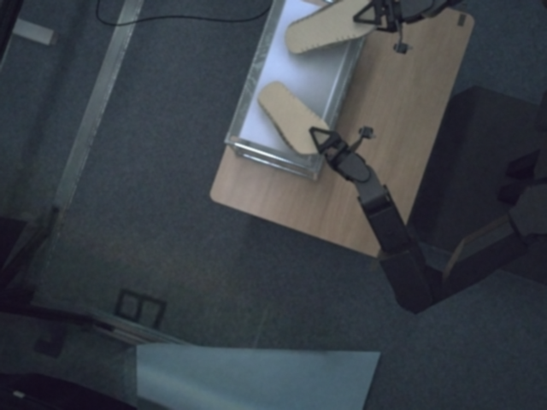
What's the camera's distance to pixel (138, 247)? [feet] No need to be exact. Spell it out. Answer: Eight feet.
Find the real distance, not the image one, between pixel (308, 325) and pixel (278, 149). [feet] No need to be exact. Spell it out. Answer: Three feet.
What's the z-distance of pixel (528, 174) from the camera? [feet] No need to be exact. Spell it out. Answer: Seven feet.
